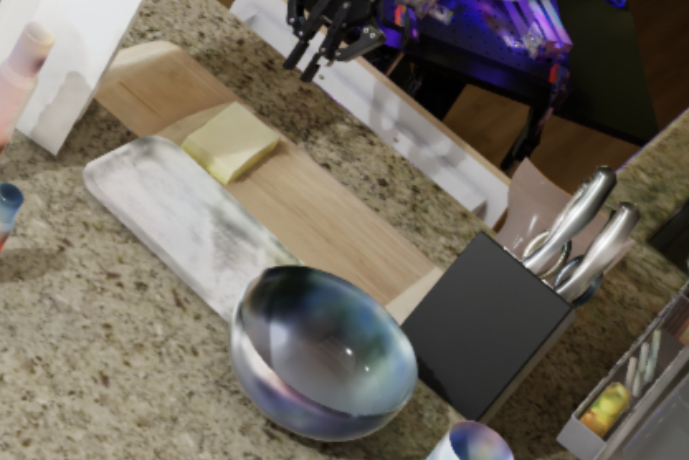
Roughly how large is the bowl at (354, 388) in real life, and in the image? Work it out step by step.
Actual size: about 19.7 cm
Opposite edges: (246, 282), (386, 423)
Size in pixels = sqrt((386 - 246)^2 + (423 - 282)^2) = 199 px
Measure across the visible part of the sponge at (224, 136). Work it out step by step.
Actual size: about 7.1 cm
Opposite edges: (208, 122), (254, 163)
Size in pixels = sqrt((254 - 208)^2 + (163 - 122)^2) = 62 px
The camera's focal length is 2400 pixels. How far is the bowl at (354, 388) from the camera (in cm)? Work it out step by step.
Distance from the camera = focal length * actual size / size in pixels = 2400 * 19.7 / 199 = 237.6 cm
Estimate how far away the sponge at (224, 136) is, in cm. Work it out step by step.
Distance from the camera = focal length * actual size / size in pixels = 2400 * 7.1 / 62 = 274.8 cm
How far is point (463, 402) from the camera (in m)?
2.519
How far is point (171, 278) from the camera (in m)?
2.429
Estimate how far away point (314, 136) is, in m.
2.927
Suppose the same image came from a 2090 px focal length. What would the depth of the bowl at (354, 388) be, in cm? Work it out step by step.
Distance from the camera = focal length * actual size / size in pixels = 2090 * 19.7 / 199 = 206.9 cm
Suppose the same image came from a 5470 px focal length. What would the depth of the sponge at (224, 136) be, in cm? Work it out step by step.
Distance from the camera = focal length * actual size / size in pixels = 5470 * 7.1 / 62 = 626.4 cm
